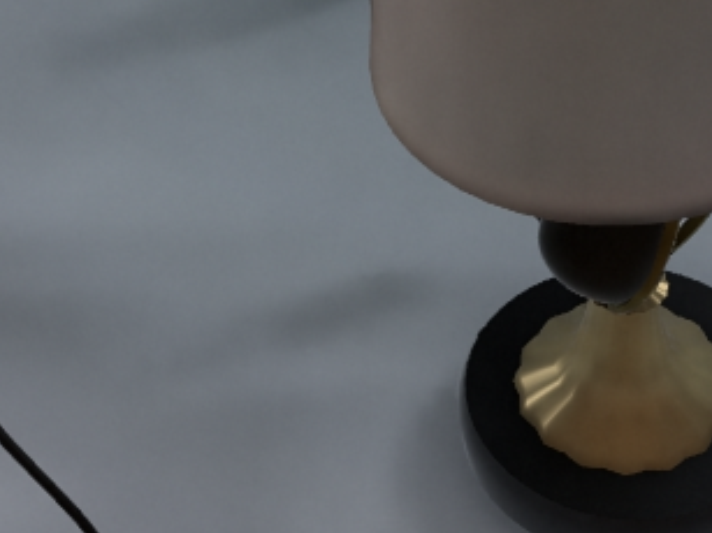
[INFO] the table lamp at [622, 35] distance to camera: 17 inches
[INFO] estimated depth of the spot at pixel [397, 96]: 20 inches
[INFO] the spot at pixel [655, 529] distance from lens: 24 inches
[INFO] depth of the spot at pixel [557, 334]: 26 inches
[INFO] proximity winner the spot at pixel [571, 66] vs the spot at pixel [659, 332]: The spot at pixel [571, 66]
